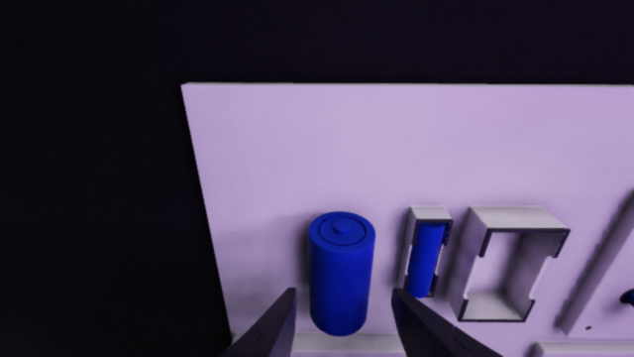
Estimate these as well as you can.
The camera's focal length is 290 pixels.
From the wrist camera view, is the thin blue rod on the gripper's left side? no
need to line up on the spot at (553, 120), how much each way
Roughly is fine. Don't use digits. right four inches, then up three inches
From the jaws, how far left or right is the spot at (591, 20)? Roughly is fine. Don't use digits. right four inches
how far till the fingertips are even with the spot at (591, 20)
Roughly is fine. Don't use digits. one inch
